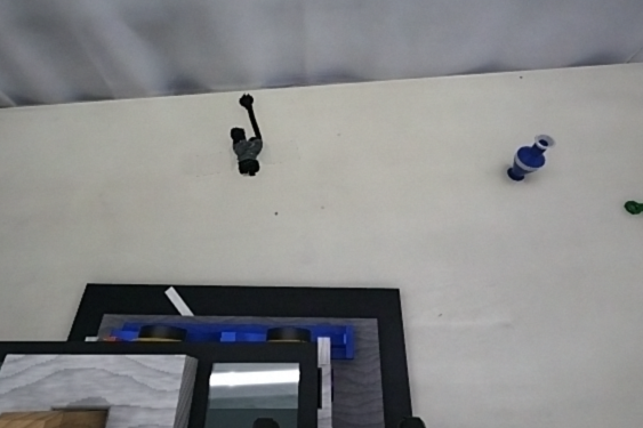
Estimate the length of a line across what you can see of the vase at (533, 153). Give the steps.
Physical size ≈ 6.5 cm
Endpoints: (510, 177), (551, 136)
Apparent size = √((551 - 510)² + (177 - 136)²) = 58 px
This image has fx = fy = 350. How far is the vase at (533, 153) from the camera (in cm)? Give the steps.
Distance = focal length · physical size / apparent size = 350 · 6.5 / 58 = 39.2 cm
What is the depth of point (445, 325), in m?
0.327
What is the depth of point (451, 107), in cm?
46.8
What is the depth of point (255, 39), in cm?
42.5
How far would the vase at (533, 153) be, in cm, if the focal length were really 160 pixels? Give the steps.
Distance = focal length · physical size / apparent size = 160 · 6.5 / 58 = 17.9 cm
